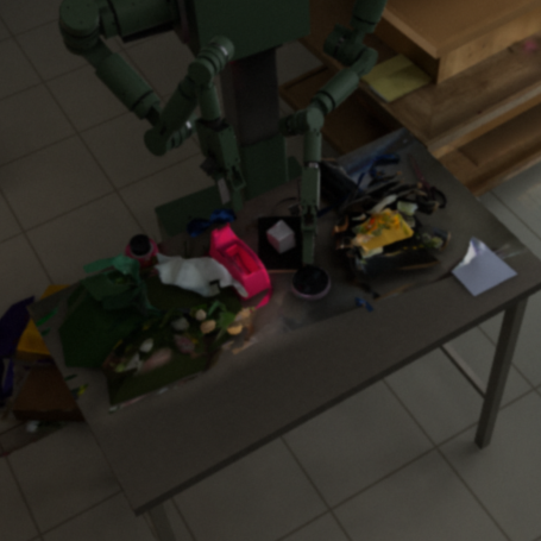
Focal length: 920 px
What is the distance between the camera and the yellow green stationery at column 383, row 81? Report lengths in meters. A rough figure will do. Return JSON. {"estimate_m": 3.1}
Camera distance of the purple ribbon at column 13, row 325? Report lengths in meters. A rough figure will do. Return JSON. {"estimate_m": 3.3}
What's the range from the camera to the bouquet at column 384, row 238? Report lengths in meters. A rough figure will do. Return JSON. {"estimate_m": 2.2}
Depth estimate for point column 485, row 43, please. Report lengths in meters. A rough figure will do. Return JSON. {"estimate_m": 3.1}
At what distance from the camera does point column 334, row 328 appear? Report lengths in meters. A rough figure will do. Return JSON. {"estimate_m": 2.2}
